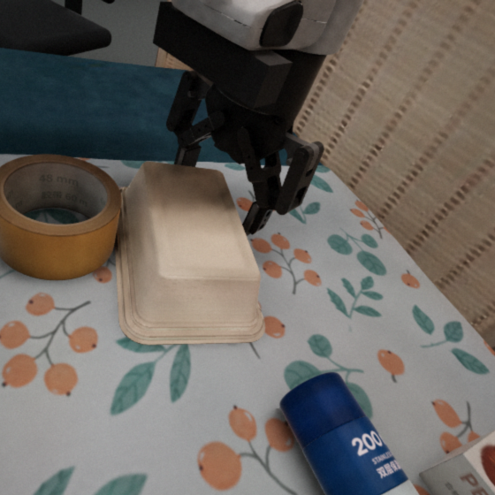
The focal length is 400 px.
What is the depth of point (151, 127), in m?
0.516
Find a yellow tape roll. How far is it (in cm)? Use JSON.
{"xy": [57, 172], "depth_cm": 33.9}
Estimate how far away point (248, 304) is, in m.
0.307
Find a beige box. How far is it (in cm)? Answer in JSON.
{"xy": [167, 235], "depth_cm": 30.4}
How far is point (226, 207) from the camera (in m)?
0.349
